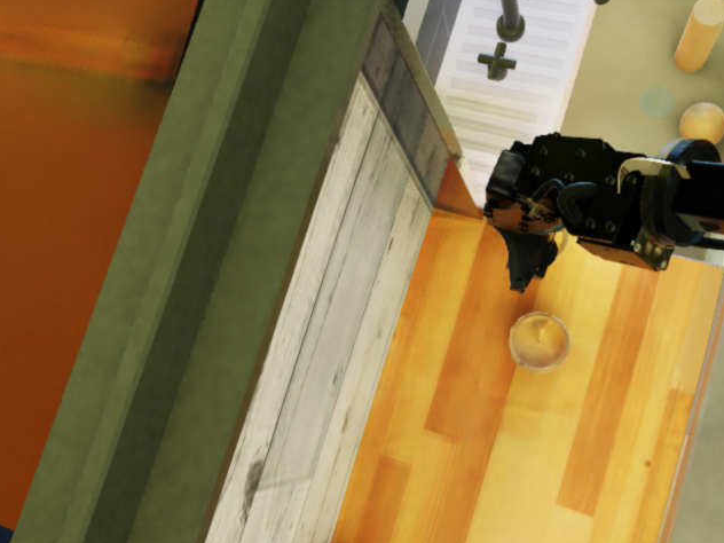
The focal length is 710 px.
<question>Please compare the tall wooden cylinder at column 703, row 37 and point column 309, row 402 and say which is nearer to the camera.</question>
<answer>point column 309, row 402</answer>
<question>Please identify which of point column 207, row 134 and the wooden ball at column 697, row 120 is nearest the camera.</question>
<answer>point column 207, row 134</answer>
<question>please estimate depth for point column 327, row 281</question>
<answer>41.6 cm</answer>
<question>What distance separates point column 695, row 46 from the camera?</question>
<answer>65.2 cm</answer>
<question>what is distance of point column 563, row 384 to the camera</question>
<answer>58.7 cm</answer>
<question>need distance the tall wooden cylinder at column 703, row 37 to the wooden ball at column 697, row 120</question>
<answer>7.3 cm</answer>
<question>How far into the scene is point column 612, row 461, counting from the camera?</question>
<answer>56.7 cm</answer>
